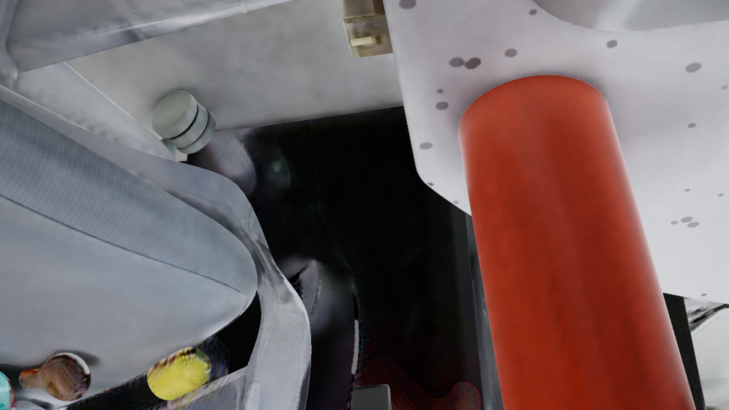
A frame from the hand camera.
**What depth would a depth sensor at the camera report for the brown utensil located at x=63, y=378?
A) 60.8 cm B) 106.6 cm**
A

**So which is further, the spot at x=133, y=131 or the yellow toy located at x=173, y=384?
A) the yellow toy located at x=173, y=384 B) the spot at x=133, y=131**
B

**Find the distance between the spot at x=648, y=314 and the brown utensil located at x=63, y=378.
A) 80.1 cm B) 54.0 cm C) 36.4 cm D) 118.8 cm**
B

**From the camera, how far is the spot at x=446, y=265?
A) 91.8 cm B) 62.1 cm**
A

